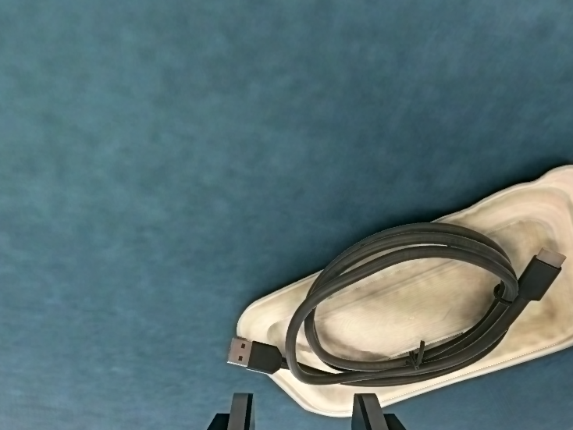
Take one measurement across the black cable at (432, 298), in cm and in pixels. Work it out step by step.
Actual size ≈ 16.2 cm
Edge pixels: (229, 349), (561, 266)
Size in the image = √((561 - 229)² + (349 - 266)²) = 342 px
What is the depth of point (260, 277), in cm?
16.3
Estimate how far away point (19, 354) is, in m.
0.196
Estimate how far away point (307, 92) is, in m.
0.119
